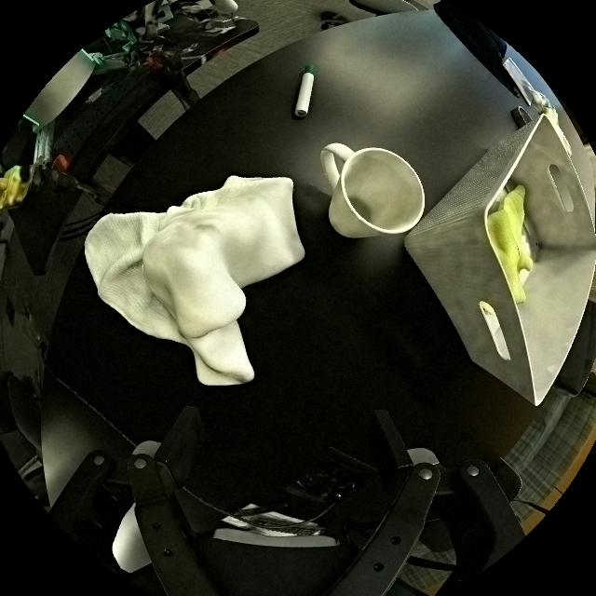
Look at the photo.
Image-frame vertical shift to point the jaws at the white towel at (x=253, y=224) - Up
lateral gap from the jaws to the point at (x=456, y=206) - 177 mm to the right
approach-axis distance from fingertips to the green-capped white marker at (x=304, y=91) - 186 mm
gripper approach offset of the white mug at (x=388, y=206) - 149 mm
side shift to align with the white towel at (x=253, y=224) - 36 mm to the left
gap fingertips the white storage box at (x=535, y=326) - 437 mm
side offset from the gripper to the white mug - 110 mm to the right
